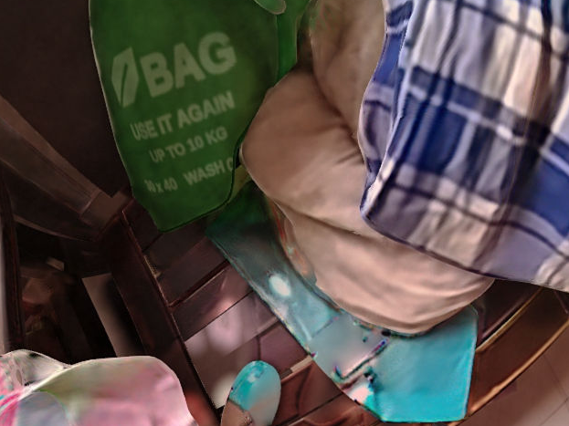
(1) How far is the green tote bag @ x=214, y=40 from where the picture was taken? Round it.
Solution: 28 centimetres
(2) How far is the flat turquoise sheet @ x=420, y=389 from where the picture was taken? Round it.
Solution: 27 centimetres
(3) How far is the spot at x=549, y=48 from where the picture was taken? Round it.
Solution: 12 centimetres
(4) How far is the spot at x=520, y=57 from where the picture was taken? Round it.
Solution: 13 centimetres
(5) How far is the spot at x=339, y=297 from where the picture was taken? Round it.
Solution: 32 centimetres
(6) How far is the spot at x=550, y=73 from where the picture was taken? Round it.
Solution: 13 centimetres
